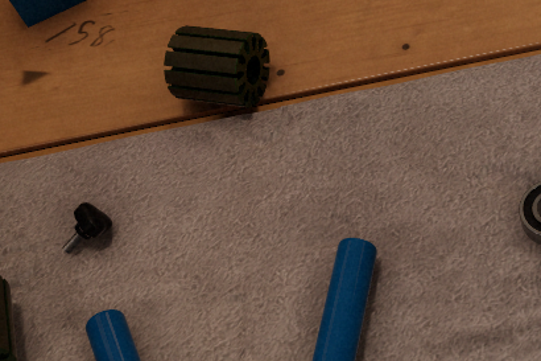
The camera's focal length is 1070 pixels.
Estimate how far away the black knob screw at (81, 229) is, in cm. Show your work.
Actual size ≈ 2.7 cm
Edges: (63, 248), (101, 210)
Apparent size = √((101 - 63)² + (248 - 210)²) = 54 px
Distance = focal length · actual size / apparent size = 1070 · 2.7 / 54 = 53.5 cm
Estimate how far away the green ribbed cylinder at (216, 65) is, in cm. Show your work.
Actual size ≈ 5.6 cm
Edges: (164, 60), (269, 71)
Apparent size = √((269 - 164)² + (71 - 60)²) = 106 px
Distance = focal length · actual size / apparent size = 1070 · 5.6 / 106 = 56.5 cm
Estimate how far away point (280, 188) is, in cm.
53.7
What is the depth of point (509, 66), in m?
0.56
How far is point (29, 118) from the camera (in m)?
0.60
